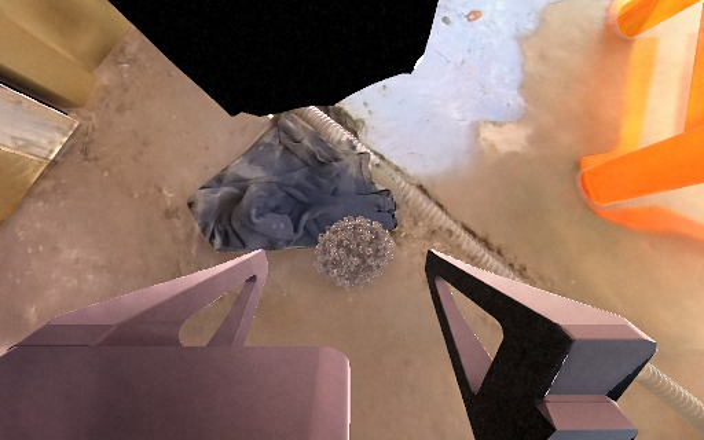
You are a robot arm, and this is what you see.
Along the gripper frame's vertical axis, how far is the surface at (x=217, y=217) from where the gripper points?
down 0.8 inches
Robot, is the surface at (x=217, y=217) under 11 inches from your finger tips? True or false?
true
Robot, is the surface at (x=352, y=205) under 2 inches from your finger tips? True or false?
false
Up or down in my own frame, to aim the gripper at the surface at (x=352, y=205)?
down
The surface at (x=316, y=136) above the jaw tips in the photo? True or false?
true
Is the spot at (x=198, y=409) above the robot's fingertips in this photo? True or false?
false
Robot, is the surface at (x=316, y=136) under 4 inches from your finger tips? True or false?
false
